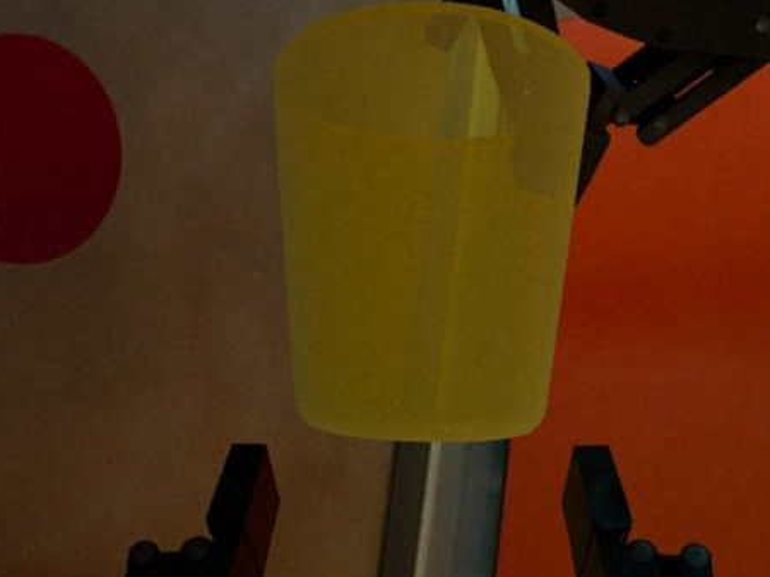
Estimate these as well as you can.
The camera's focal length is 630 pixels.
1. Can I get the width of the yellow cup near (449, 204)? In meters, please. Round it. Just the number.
0.06
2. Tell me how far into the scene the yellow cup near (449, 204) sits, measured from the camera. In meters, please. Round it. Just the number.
0.11
